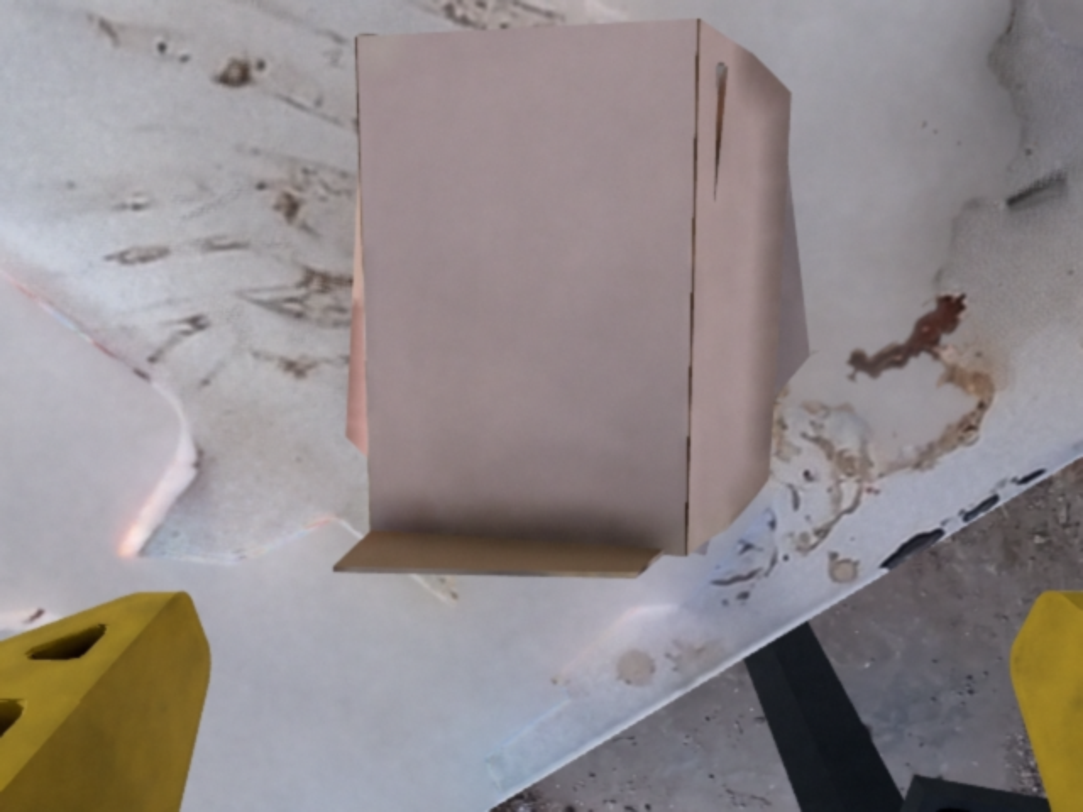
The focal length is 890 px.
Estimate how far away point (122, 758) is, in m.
0.085
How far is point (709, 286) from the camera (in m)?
0.155
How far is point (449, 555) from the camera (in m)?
0.161
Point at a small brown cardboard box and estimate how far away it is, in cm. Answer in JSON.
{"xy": [594, 171], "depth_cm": 14.8}
